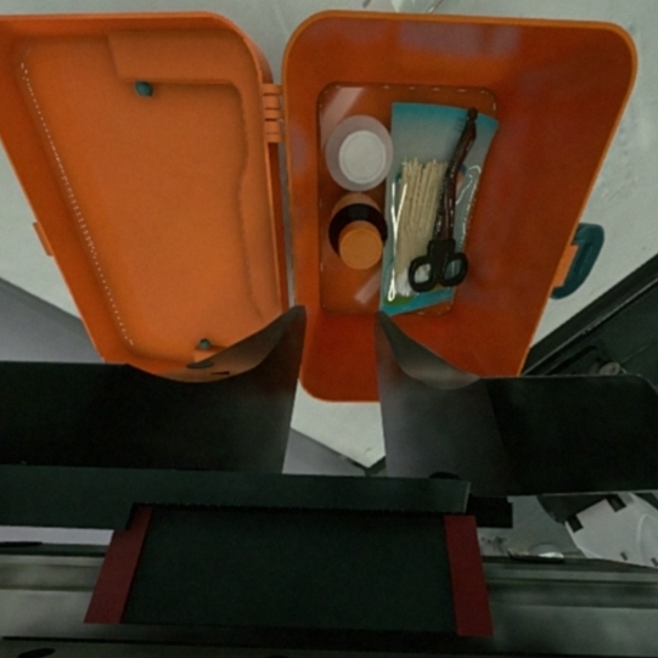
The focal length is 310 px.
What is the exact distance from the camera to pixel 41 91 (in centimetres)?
17.9

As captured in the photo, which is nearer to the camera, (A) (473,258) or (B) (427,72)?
(B) (427,72)

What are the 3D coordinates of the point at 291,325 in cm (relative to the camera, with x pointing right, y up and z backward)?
(-1.4, 0.3, -12.0)

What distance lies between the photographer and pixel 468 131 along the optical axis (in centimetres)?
21.8

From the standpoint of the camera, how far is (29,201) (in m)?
0.192

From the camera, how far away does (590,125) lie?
0.140 meters

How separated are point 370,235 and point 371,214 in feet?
0.098

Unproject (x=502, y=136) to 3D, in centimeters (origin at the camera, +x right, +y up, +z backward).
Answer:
(13.5, 14.9, -21.7)

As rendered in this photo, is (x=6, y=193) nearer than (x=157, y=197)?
No

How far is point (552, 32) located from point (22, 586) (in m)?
0.214

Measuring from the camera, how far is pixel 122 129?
18.0 centimetres

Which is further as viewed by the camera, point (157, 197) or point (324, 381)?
point (324, 381)

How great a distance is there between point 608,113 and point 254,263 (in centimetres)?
20.1

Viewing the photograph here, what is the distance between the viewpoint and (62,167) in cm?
20.1

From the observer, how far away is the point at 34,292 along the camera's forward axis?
1.104 feet

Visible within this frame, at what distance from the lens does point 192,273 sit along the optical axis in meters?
0.224

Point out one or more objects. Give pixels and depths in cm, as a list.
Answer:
- white bottle [365, 161]: 16.4 cm
- orange capped bottle [354, 249]: 19.4 cm
- brown bottle [358, 207]: 21.0 cm
- black handled scissors [438, 265]: 26.8 cm

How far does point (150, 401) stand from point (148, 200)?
0.676ft
